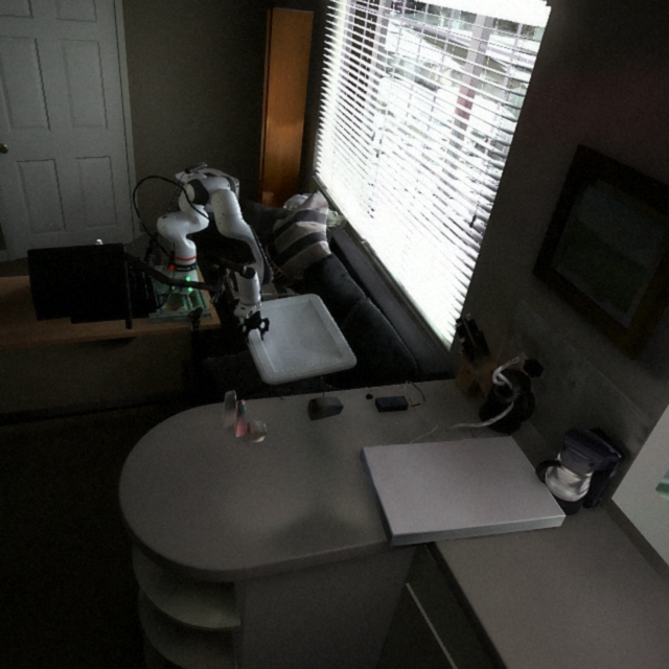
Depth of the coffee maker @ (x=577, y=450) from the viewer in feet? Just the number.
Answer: 5.1
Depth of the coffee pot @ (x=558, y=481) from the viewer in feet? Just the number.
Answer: 5.3
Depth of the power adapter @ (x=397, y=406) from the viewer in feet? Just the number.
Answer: 6.3
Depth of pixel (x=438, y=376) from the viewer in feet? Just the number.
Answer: 8.0
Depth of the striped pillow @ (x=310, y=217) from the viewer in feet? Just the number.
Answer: 10.6
